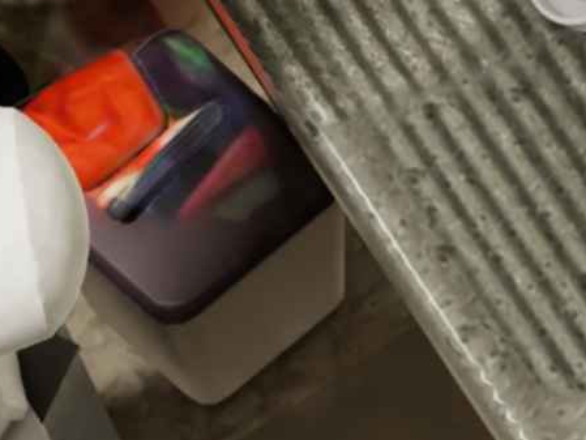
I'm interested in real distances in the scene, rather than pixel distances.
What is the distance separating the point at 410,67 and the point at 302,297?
2.331ft

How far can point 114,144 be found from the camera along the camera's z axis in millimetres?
1832

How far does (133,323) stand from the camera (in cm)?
203.4

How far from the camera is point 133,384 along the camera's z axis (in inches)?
91.18

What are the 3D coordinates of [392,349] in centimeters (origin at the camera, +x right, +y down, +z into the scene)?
(9.0, 11.7, 232.5)

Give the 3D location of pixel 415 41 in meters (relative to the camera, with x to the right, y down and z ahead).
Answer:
(0.069, -0.100, 1.443)

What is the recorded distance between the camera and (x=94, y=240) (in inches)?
72.89

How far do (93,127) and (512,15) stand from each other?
1.439 feet

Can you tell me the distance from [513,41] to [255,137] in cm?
41.8

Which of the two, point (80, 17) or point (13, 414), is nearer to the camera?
point (13, 414)

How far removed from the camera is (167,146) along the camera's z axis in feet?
5.974

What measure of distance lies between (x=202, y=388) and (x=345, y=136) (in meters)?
0.853

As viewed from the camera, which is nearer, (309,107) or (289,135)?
(309,107)

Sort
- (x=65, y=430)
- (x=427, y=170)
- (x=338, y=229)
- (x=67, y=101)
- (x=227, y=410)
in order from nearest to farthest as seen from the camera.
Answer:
(x=427, y=170)
(x=65, y=430)
(x=67, y=101)
(x=338, y=229)
(x=227, y=410)

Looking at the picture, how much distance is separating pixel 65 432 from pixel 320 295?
63.9 cm

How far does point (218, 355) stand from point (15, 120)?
107.1 cm

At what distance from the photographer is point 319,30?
4.620 feet

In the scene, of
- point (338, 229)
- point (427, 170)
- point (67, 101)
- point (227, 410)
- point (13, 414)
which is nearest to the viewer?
point (13, 414)

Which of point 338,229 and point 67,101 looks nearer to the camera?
point 67,101

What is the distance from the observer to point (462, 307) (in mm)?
1352

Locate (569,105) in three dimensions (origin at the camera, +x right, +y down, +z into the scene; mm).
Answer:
(158, -66, 1474)

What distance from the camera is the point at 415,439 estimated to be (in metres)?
2.309

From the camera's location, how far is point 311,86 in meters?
1.376
